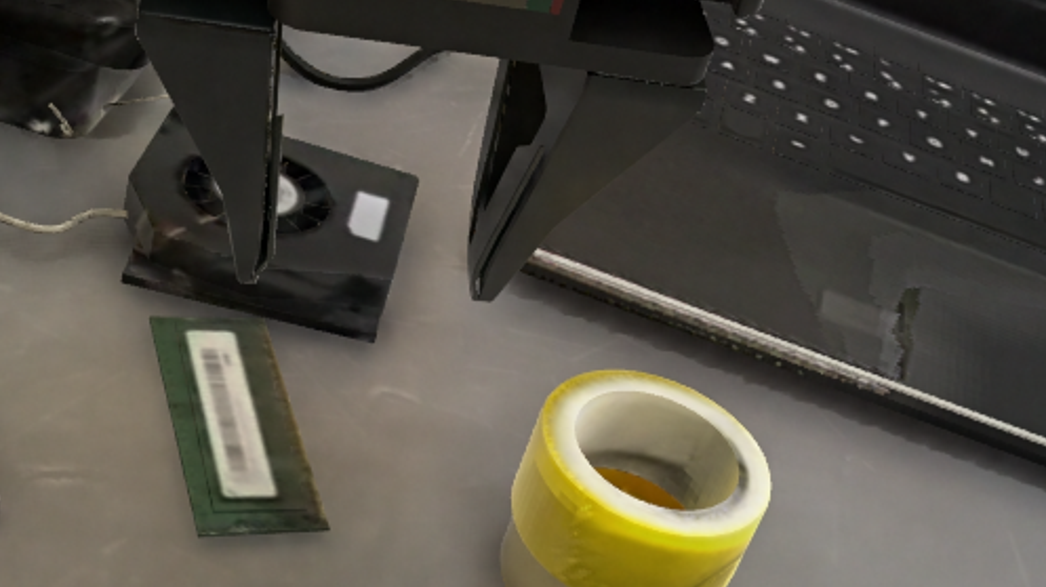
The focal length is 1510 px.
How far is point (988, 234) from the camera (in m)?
0.478
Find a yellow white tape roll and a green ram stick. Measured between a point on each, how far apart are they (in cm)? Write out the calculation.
Yellow white tape roll: pixel (703, 455), depth ≈ 31.6 cm
Green ram stick: pixel (262, 442), depth ≈ 32.4 cm
Offset across the image ≈ 9.4 cm
Depth offset = 32.4 − 31.6 = 0.8 cm
Straight-line distance = √(offset across the image² + depth offset²) = √(9.4² + 0.8²) = 9.4 cm
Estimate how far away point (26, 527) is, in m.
0.290
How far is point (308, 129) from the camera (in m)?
0.442
